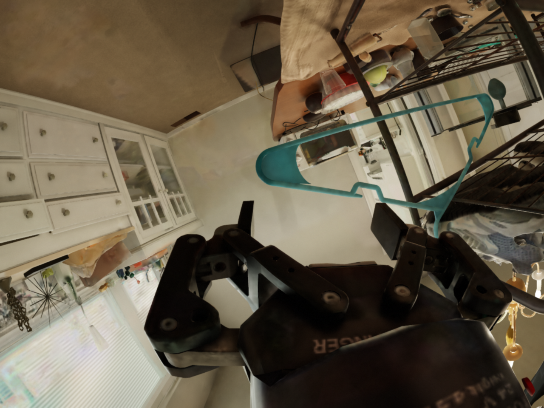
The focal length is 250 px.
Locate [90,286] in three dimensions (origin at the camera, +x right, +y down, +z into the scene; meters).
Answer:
(-1.054, 0.478, 1.162)

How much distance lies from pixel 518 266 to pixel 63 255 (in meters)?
1.41

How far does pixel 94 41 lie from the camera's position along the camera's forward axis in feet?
2.63

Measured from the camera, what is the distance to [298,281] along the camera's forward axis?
8.1cm

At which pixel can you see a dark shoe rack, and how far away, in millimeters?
(398, 93), 348 millimeters

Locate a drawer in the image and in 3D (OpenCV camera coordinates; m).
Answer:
(83, 181), at (-1.048, -0.124, 1.137)

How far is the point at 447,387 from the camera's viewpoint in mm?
27

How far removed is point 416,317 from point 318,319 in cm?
3.4

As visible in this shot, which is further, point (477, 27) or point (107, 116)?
point (107, 116)

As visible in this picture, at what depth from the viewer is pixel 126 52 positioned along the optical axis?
102.5 cm

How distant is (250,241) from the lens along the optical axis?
11.0 cm

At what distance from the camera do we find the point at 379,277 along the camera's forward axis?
9.1cm

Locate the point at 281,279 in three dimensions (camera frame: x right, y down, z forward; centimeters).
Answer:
(0.3, 2.5, 8.3)

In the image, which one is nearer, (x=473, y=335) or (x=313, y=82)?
(x=473, y=335)

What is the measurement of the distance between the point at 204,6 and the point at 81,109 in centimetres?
100.8

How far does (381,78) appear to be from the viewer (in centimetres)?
54.2

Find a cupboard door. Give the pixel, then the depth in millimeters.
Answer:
(139, 185), 1723 millimeters

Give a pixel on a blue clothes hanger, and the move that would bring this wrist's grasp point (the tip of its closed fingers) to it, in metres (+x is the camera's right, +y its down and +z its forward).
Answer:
[279,167], offset (-0.022, -0.038, 0.071)

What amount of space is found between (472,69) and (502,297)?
1.663ft

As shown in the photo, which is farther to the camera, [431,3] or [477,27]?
[431,3]

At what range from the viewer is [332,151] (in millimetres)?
1118
